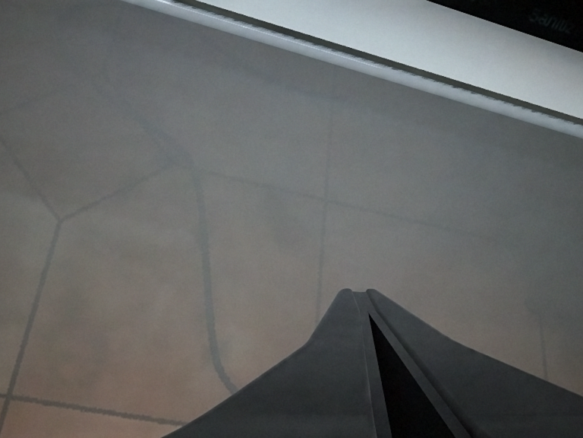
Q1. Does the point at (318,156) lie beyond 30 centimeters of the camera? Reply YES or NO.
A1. NO

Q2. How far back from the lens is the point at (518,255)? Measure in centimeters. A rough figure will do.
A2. 20

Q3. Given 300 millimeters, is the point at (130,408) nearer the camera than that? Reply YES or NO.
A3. NO

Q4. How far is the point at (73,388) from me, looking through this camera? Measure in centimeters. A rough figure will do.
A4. 37

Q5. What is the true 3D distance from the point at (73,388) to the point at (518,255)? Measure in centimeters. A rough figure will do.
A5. 25

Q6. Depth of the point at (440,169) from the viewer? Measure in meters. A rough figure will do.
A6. 0.17

